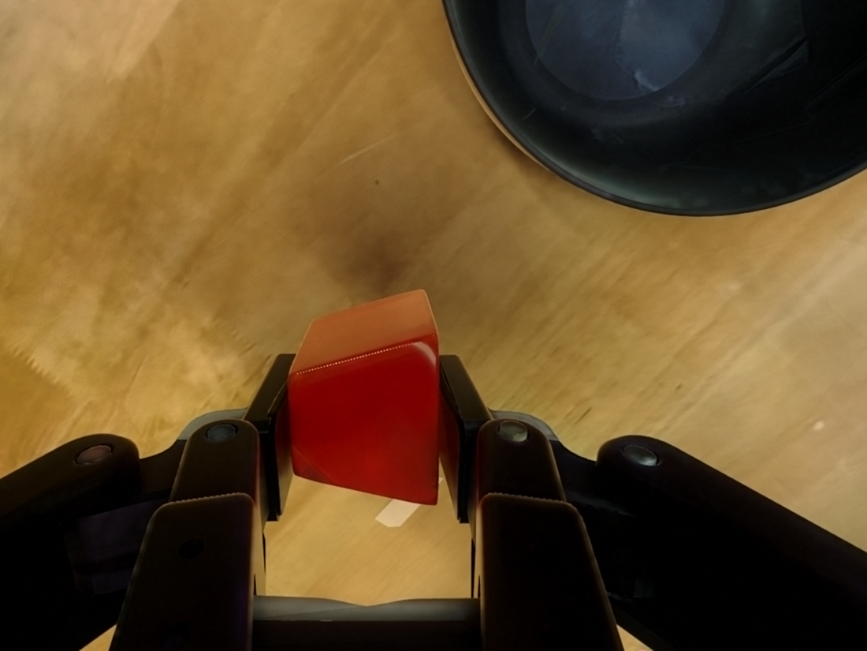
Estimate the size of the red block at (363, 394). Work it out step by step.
Actual span ≈ 4.7 cm
Edge pixels: (363, 303), (363, 492)
Apparent span = 492 − 303 = 189 px
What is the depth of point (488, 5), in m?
0.187
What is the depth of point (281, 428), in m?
0.092
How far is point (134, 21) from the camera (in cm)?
19.8
